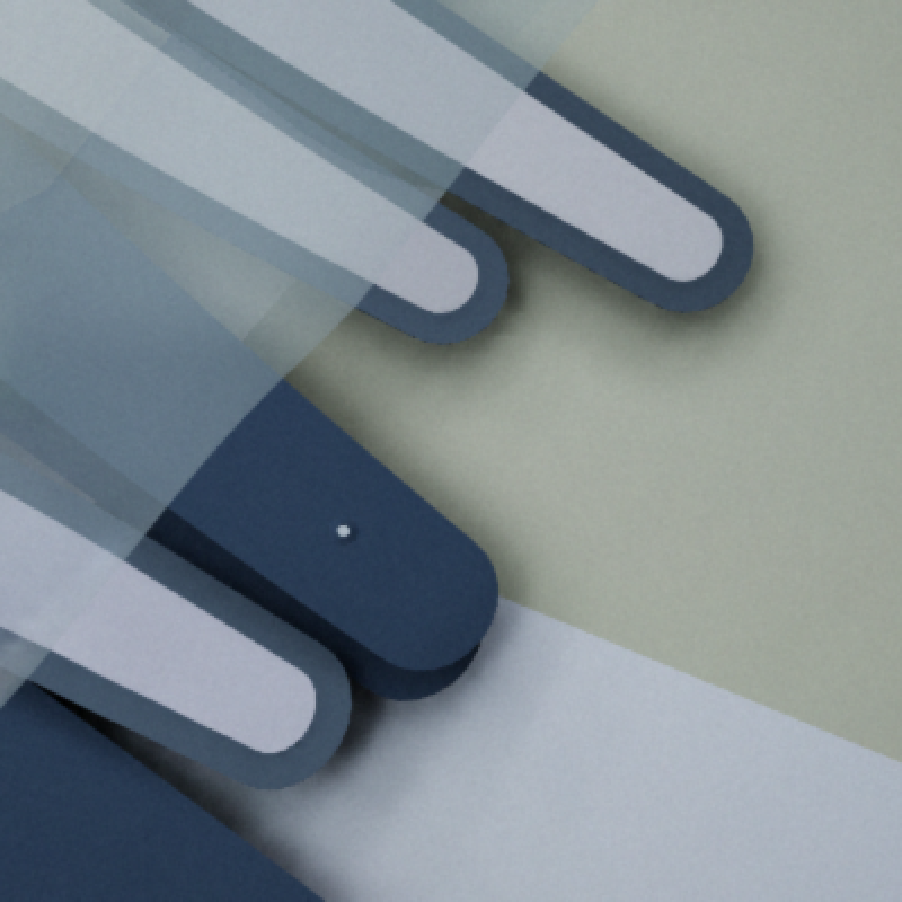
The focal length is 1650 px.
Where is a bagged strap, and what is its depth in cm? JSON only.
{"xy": [314, 517], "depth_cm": 33.3}
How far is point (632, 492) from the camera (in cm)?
35.5
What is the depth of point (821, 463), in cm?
35.8
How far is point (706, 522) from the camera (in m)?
0.353
